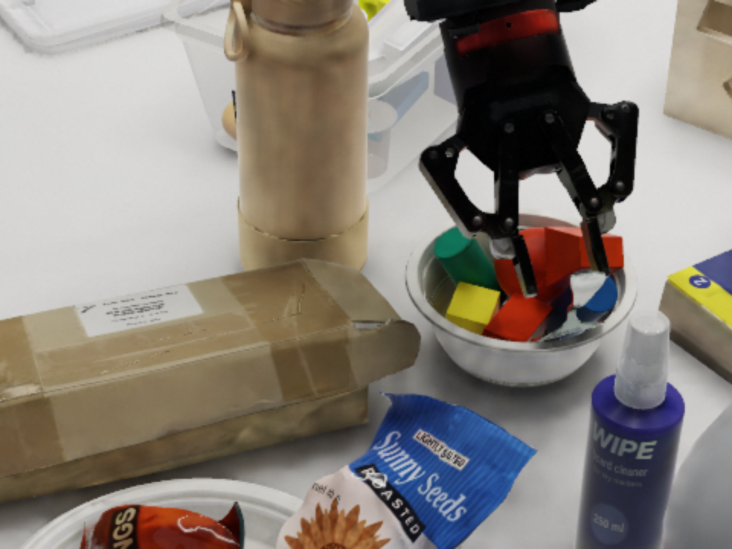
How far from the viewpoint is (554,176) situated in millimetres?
1403

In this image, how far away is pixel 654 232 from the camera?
1.345 meters

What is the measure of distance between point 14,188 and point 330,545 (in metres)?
0.497

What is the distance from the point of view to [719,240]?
1.338 metres

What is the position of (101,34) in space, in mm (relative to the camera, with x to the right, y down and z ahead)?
(-228, -207, 1551)

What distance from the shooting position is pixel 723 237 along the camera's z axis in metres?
1.341

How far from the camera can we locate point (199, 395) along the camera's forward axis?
1.099 metres

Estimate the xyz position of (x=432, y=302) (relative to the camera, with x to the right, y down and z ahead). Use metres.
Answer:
(0.046, 0.019, 1.230)

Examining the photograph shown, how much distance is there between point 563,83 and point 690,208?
1.049ft

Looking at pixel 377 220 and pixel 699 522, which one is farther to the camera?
pixel 377 220

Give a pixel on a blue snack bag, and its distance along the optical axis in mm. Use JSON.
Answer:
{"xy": [410, 453], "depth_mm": 1023}

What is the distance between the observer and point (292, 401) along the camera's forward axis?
1110mm

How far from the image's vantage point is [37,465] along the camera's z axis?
1071mm

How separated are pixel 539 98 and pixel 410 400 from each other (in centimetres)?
20.0

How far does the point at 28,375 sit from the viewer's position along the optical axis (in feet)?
3.605

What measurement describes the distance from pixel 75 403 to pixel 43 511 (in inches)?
3.00

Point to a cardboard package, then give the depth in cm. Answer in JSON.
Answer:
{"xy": [197, 395], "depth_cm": 109.9}

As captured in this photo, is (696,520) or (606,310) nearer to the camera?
(696,520)
